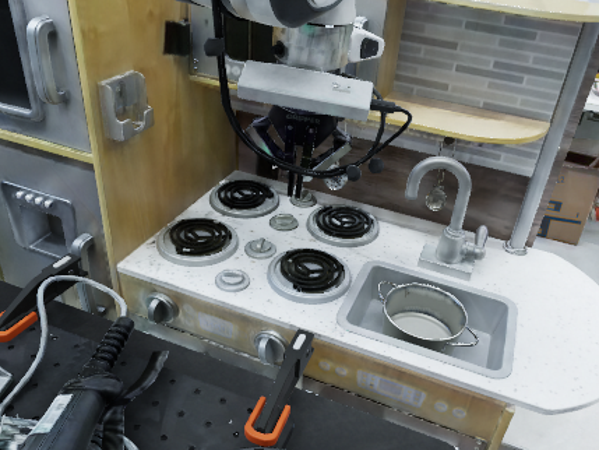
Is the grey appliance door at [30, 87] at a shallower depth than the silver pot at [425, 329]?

yes

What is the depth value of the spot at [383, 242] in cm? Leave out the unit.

95.0

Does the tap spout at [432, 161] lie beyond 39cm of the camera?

yes

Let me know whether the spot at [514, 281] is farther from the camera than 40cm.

yes

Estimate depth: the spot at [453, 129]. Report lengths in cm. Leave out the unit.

77.2

